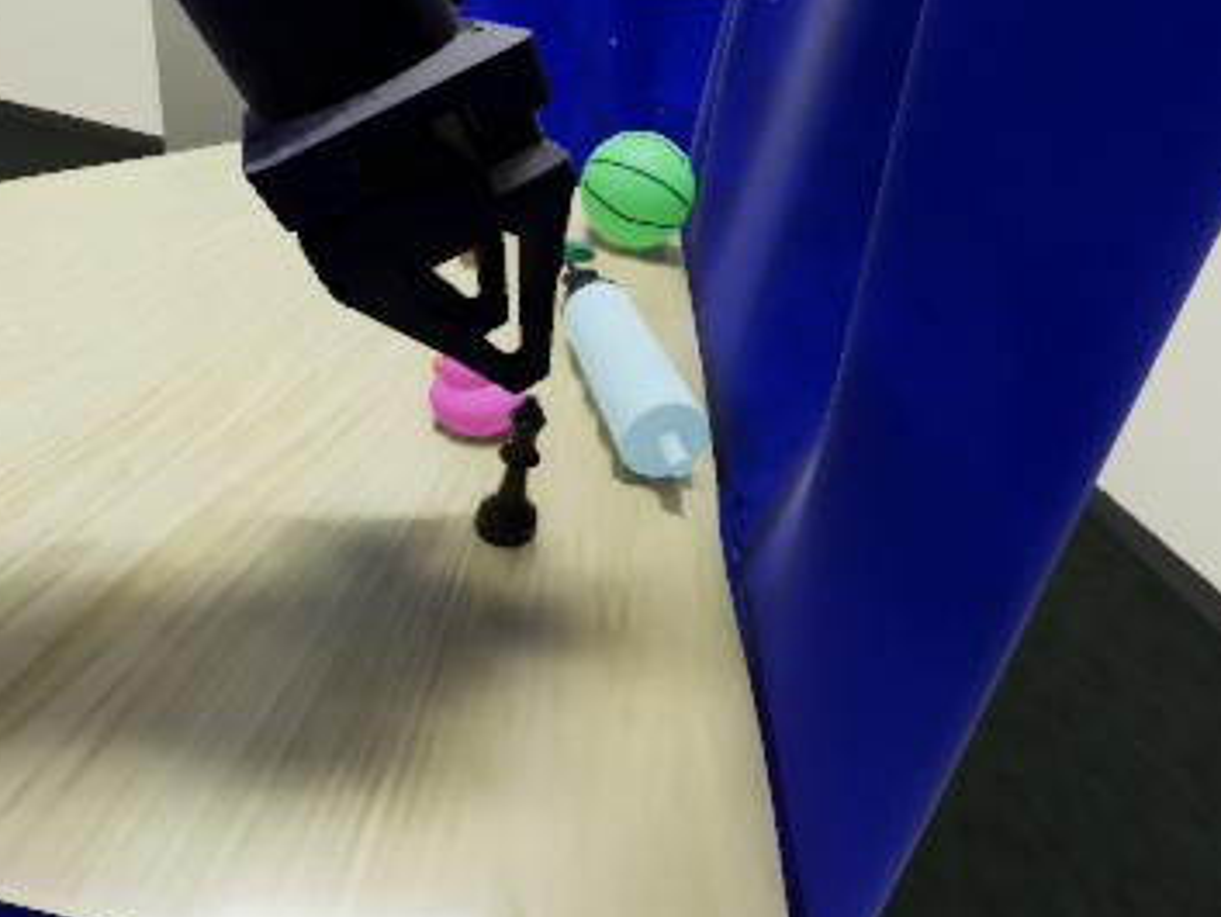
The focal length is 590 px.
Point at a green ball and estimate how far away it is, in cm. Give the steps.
Pixel: (645, 174)
Edges: (638, 131), (638, 248)
Size in pixels = 248 − 131 = 117 px
True size ≈ 12.8 cm
Distance from the camera = focal length × true size ÷ size in pixels = 590 × 12.8 ÷ 117 = 64.5 cm
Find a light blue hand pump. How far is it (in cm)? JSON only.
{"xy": [669, 413], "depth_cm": 29.8}
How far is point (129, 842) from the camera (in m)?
0.142
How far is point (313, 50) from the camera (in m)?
0.125
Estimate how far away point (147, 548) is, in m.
0.213
